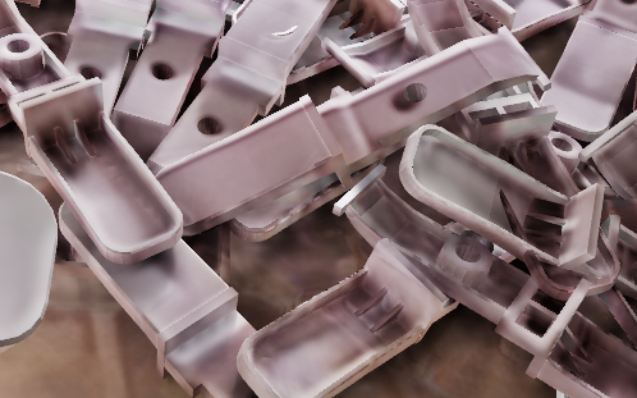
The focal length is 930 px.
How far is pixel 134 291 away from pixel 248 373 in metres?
0.031

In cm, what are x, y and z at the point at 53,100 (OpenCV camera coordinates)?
(-6.3, -2.3, 21.6)

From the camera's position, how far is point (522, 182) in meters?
0.231

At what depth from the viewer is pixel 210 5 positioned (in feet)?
0.866

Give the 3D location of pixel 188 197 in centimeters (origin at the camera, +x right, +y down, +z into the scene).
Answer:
(-3.1, 0.0, 22.2)

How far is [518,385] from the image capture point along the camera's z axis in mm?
222

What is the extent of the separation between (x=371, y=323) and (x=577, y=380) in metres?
0.046

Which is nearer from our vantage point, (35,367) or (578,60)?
(35,367)

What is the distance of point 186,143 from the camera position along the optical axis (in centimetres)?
24.0

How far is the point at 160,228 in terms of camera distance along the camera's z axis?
0.210 metres

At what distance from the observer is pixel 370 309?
0.220 metres

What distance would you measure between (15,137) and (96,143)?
3.4 cm

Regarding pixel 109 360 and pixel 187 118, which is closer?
pixel 109 360

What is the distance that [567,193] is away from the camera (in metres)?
0.234

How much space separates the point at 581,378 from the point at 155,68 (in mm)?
136

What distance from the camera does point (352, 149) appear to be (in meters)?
0.227

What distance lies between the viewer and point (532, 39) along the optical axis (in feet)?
1.004

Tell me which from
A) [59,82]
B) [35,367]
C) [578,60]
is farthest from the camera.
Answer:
[578,60]

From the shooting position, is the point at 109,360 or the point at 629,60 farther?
the point at 629,60

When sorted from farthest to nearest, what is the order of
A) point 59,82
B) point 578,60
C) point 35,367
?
point 578,60 → point 59,82 → point 35,367

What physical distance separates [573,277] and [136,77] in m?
0.124

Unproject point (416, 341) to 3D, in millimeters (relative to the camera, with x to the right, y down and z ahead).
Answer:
(23, 33, 218)

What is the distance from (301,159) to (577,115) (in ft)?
0.292
